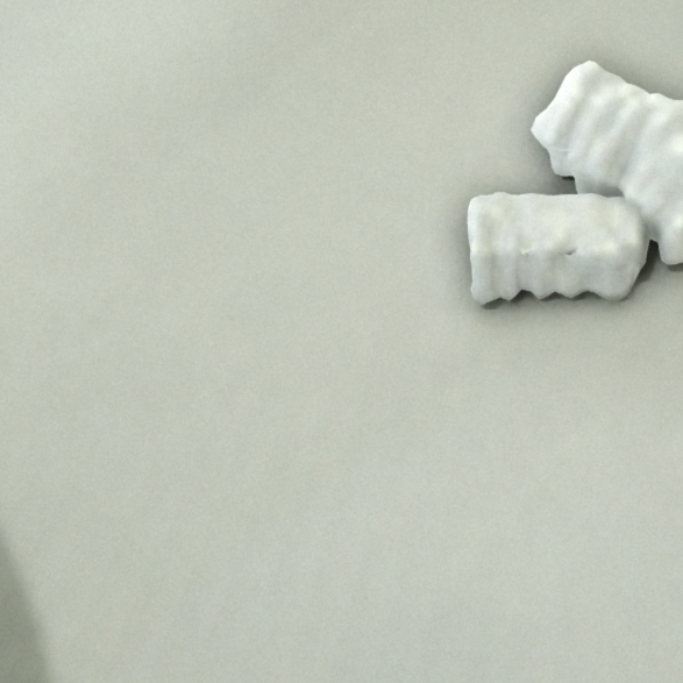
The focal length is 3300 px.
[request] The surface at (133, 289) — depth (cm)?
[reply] approx. 42.2 cm
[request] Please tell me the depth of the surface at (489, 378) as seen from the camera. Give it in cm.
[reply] approx. 40.8 cm
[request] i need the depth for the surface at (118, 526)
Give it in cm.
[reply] approx. 40.3 cm
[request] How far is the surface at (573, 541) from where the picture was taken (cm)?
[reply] approx. 39.4 cm
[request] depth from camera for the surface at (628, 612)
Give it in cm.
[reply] approx. 38.8 cm
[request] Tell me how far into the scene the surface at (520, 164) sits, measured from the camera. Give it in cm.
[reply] approx. 42.5 cm
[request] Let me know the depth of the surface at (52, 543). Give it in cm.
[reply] approx. 40.2 cm
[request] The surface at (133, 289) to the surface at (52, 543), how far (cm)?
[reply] approx. 3.8 cm
